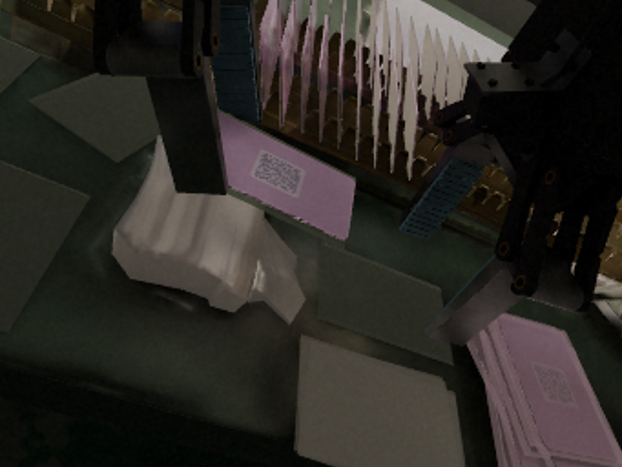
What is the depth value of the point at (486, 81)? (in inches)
The depth is 9.1in.

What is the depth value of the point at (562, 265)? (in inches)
The depth is 9.5in.

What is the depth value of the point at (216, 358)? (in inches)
The depth is 10.1in.

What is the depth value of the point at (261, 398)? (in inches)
The depth is 9.9in.

